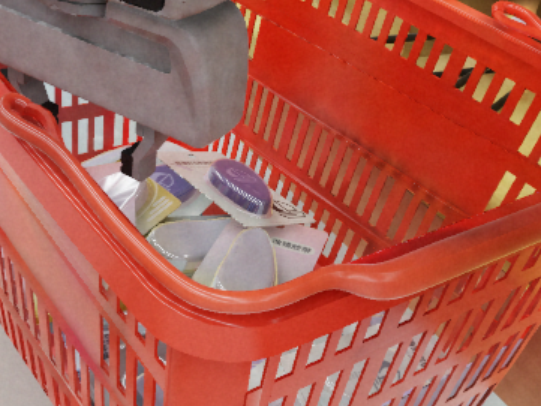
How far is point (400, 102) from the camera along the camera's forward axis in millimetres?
602

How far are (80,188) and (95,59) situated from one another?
0.583 ft

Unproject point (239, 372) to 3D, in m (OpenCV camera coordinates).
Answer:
(-0.012, 0.065, 0.334)

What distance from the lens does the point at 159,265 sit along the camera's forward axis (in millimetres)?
298

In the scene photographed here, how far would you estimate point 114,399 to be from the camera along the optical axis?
0.411 metres

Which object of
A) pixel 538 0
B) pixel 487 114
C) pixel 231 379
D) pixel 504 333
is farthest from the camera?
pixel 538 0

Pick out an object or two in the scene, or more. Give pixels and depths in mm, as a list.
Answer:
- correction tape package (261,205): 644 mm
- red plastic basket (30,210): 430 mm

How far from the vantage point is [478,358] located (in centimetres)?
48.7

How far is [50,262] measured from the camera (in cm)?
42.6

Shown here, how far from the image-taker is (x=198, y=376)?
0.335m

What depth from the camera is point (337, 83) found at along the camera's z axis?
2.120ft

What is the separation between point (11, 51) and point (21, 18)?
26 mm

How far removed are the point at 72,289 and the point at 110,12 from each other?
0.487 feet

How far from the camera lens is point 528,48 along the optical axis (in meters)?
0.524

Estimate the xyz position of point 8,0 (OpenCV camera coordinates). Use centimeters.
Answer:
(-15.5, -12.0, 50.8)

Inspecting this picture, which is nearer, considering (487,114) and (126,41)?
(126,41)

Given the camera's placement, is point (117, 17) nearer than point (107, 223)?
No

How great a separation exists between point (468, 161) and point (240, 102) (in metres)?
0.165
